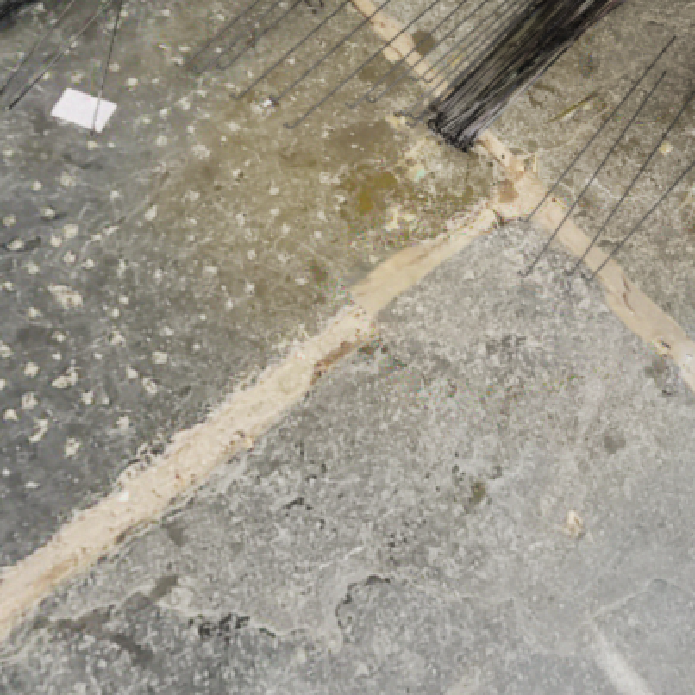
Prompt: Tell me how far into the scene pixel (440, 185) sits, measured from the camera. In centimetres, please. Use a full sentence.
Response: Looking through the camera, pixel (440, 185) is about 63.3cm away.

Prompt: Along the viewing direction, how far away is pixel (202, 126) in centimetres? Use a full sentence.
Response: Along the camera's viewing axis, pixel (202, 126) is 63.4cm out.

Prompt: Camera distance of pixel (76, 438) in centimetres? Use a full sentence.
Response: The estimated depth of pixel (76, 438) from the camera is 59.2cm.

Prompt: If I'm looking through this camera, how far away is pixel (556, 582) in centimetres? Use a full sentence.
Response: The depth of pixel (556, 582) is 58.7cm.

Prompt: Depth to pixel (383, 319), please. In centimetres, please. Use a full sentence.
Response: Looking through the camera, pixel (383, 319) is about 61.3cm away.

